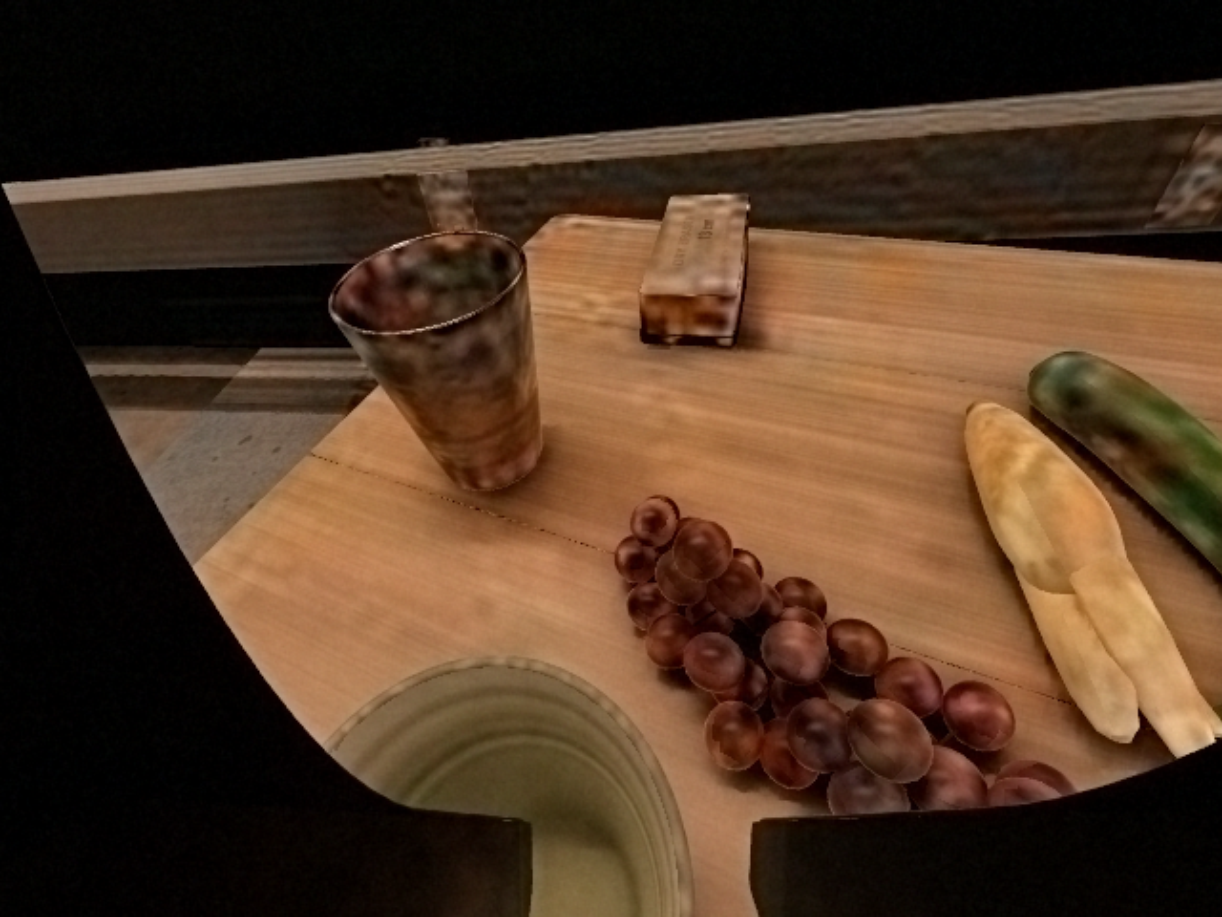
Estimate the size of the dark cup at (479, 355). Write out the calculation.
True span ≈ 10.6 cm
Edge pixels: (398, 242), (542, 444)
Span in pixels = √((542 − 398)² + (444 − 242)²) = 248 px
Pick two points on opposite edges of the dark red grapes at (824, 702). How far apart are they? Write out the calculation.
True span ≈ 5.5 cm
Edge pixels: (777, 782), (871, 624)
Span in pixels = √((871 − 777)² + (782 − 624)²) = 184 px
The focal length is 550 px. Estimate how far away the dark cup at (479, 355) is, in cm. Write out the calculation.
Depth = focal length × true span / span in pixels = 550 × 10.6 / 248 = 23.5 cm
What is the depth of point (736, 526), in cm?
22.9
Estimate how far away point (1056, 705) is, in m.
0.169
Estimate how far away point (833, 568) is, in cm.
21.0
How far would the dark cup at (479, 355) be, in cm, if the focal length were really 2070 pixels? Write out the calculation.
Depth = focal length × true span / span in pixels = 2070 × 10.6 / 248 = 88.5 cm
